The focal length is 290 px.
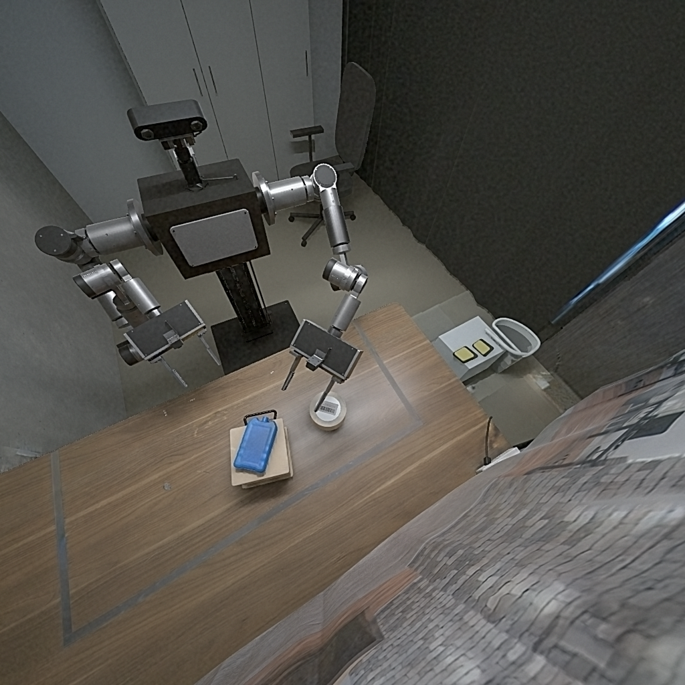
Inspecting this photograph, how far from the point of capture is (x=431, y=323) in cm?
221.8

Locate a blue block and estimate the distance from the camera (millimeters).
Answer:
(246, 457), 755 millimeters

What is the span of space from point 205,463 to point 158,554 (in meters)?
0.23

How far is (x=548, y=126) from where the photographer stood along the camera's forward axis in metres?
1.43

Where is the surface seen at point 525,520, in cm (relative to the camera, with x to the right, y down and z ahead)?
(26.2, 25.4, 41.2)

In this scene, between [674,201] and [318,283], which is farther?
[318,283]

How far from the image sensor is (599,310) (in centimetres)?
159.3

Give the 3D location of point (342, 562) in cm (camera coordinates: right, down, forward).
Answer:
(-0.1, 58.1, 76.1)

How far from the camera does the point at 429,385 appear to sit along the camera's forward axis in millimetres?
1022

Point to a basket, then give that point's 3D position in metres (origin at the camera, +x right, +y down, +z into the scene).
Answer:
(518,334), at (1.155, -0.051, 1.895)

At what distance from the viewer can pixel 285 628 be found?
58.1 cm

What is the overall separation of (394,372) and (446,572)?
68.7cm

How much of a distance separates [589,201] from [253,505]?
1.94m

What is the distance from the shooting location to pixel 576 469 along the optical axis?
459 millimetres

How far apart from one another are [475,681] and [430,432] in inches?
29.83

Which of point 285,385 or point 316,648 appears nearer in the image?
point 316,648

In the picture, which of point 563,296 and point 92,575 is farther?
point 563,296

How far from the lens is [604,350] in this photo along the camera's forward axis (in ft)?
5.41

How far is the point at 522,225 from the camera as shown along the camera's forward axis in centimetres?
173.4
